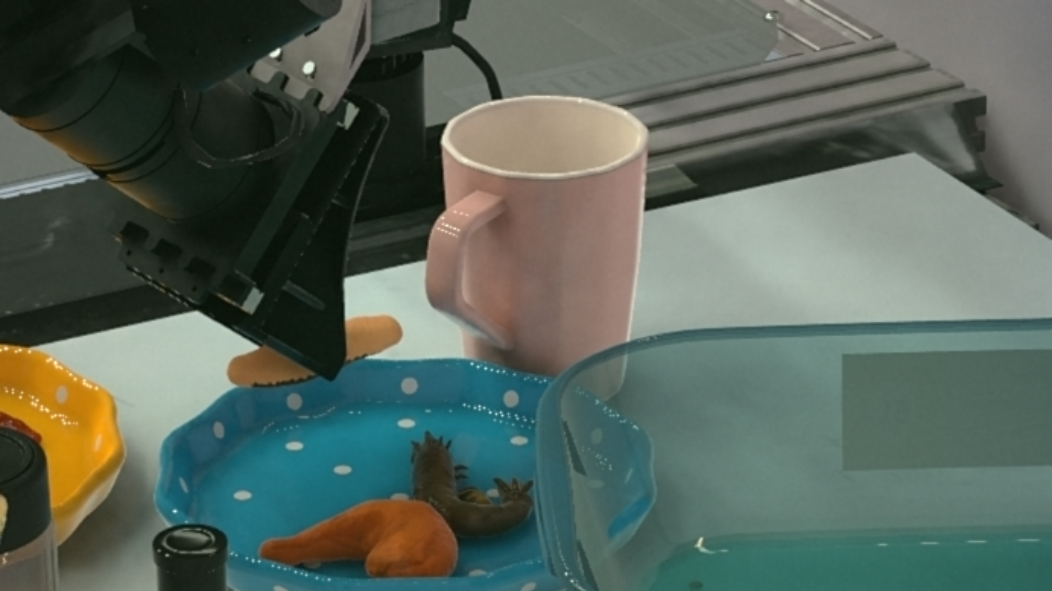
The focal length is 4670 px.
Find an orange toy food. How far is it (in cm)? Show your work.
Position in the image: (396, 534)
Endpoints: (279, 539), (455, 539)
Apparent size = 455 - 279 = 176 px
Actual size ≈ 6.8 cm
Distance = focal length · actual size / apparent size = 4670 · 6.8 / 176 = 180.4 cm
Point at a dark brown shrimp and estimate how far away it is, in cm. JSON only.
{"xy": [488, 517], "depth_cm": 180.5}
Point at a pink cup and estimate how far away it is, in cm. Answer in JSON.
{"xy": [525, 167], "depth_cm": 195.1}
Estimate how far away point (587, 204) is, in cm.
187.8
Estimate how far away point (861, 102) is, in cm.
221.9
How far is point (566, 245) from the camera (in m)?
1.883
